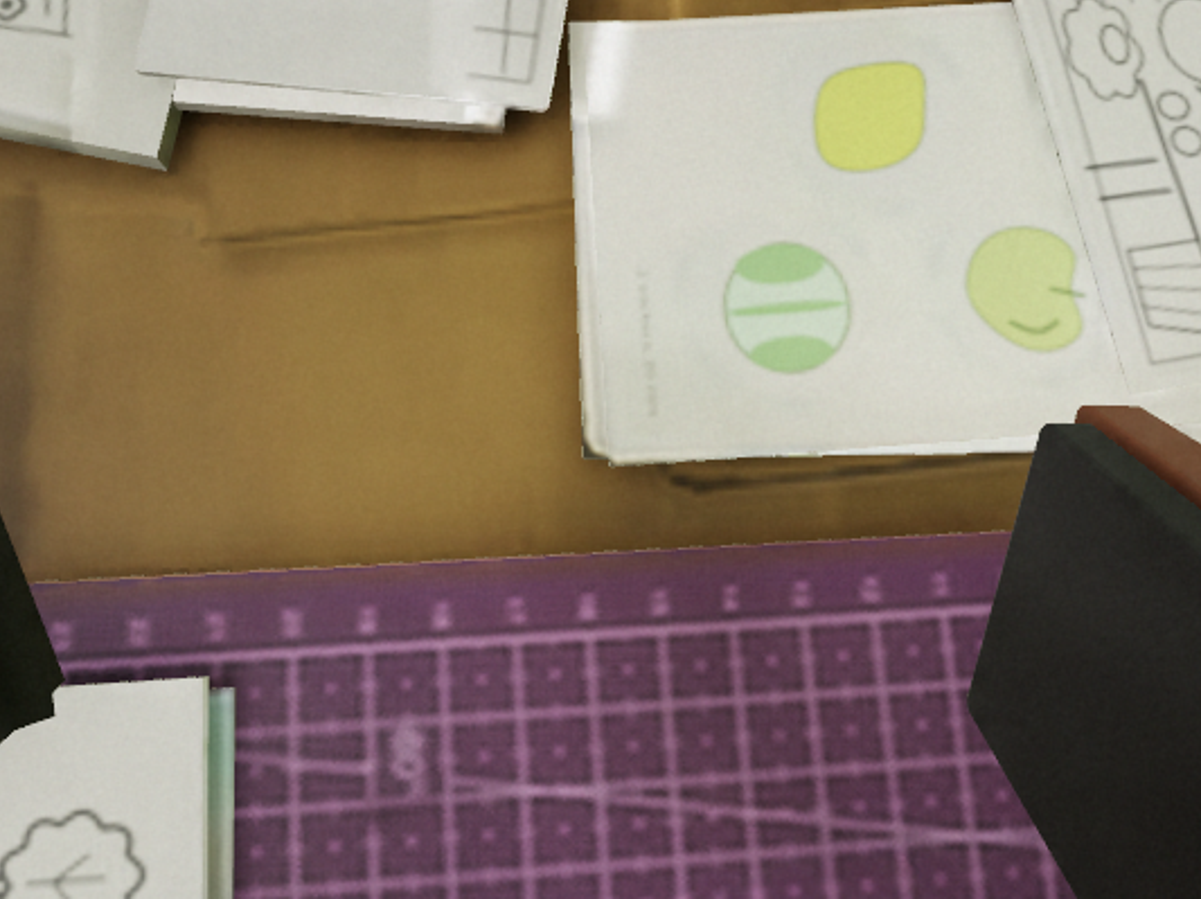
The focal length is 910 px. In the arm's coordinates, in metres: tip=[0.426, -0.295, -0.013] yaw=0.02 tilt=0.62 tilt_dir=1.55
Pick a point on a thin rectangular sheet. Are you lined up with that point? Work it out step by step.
Thin rectangular sheet: pixel (217, 724)
Where the gripper would land if it went straight down: (517, 584)
Gap right in the image ≈ -0.039 m
Gap up in the image ≈ -0.019 m
Image right, in the arm's axes = (cos(yaw), sin(yaw)) = (cos(0.02), sin(0.02)) = (1.000, 0.020)
Image up, in the arm's axes = (-sin(yaw), cos(yaw)) = (-0.020, 1.000)
Move = gap right × image right + gap up × image up = -0.039 × (1.000, 0.020) + (-0.019) × (-0.020, 1.000) = (-0.039, -0.020) m
New position = tip + move = (0.426, -0.295) + (-0.039, -0.020) = (0.387, -0.315) m
Distance to move = √((-0.039)² + (-0.020)²) = 0.044 m
Lined up (within 0.02 m)? 0.044 ≥ 0.02, so no
